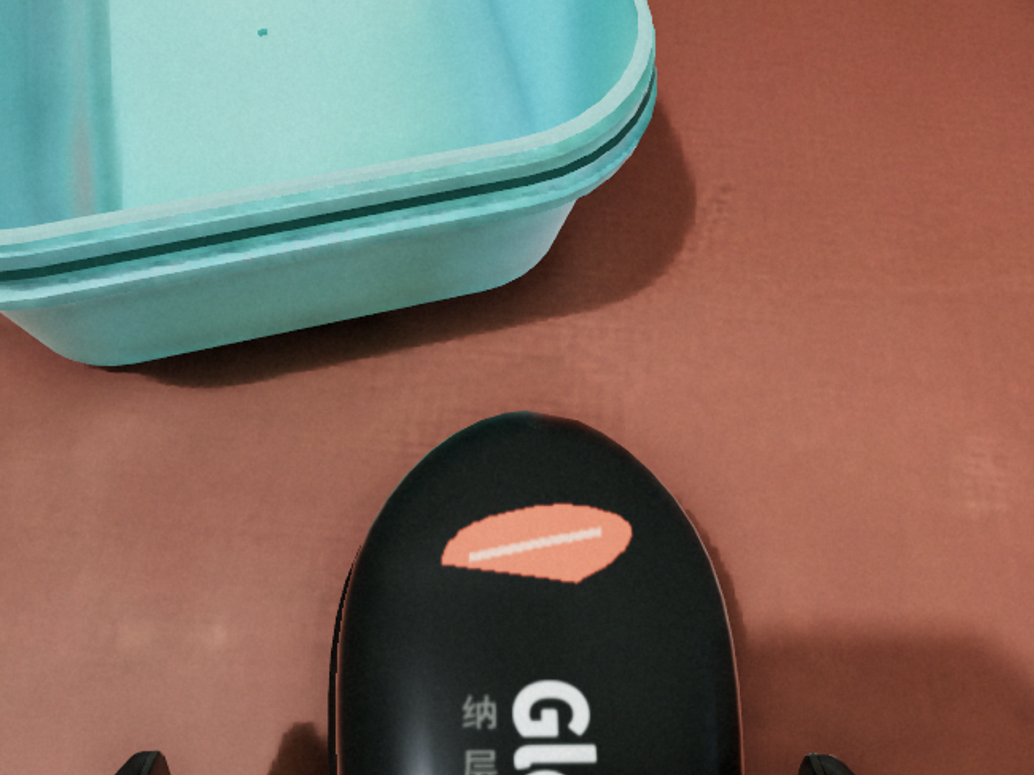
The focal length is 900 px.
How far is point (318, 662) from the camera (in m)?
0.142
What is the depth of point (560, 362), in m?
0.165
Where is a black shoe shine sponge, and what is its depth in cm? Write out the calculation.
Position in the image: (468, 691)
Edges: (329, 685), (739, 685)
Apparent size = 739 - 329 = 410 px
Physical size ≈ 5.1 cm
Depth = focal length * physical size / apparent size = 900 * 5.1 / 410 = 11.2 cm
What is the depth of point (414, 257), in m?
0.143
